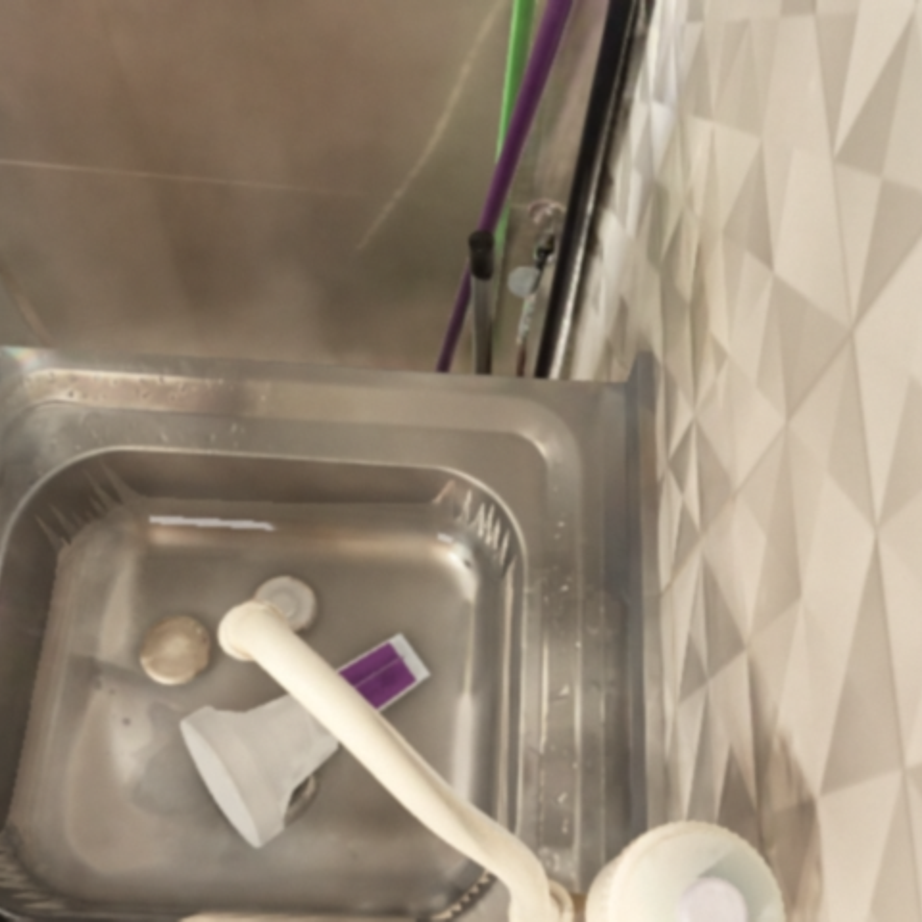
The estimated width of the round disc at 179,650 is six centimetres.
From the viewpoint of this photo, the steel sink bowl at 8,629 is eighty-two centimetres away.
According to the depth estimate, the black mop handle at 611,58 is eighty-nine centimetres from the camera.
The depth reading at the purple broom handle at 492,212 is one hundred thirteen centimetres.
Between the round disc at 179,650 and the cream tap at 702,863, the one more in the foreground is the cream tap.
